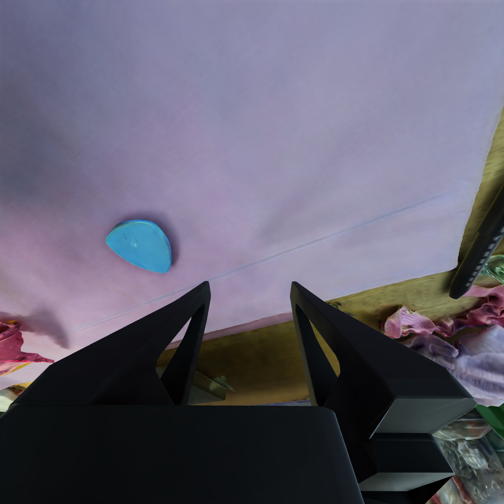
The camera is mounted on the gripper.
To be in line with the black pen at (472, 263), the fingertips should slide 17.7 centimeters to the right.
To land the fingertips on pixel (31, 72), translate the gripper 9.9 centimeters to the left, 11.4 centimeters up and 1.6 centimeters forward.
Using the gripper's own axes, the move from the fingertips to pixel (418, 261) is 13.9 centimeters to the right, 0.6 centimeters up and 2.7 centimeters forward.
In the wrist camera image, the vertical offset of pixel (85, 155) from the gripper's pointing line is 8.2 centimeters up.
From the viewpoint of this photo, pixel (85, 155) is 9.3 centimeters away.
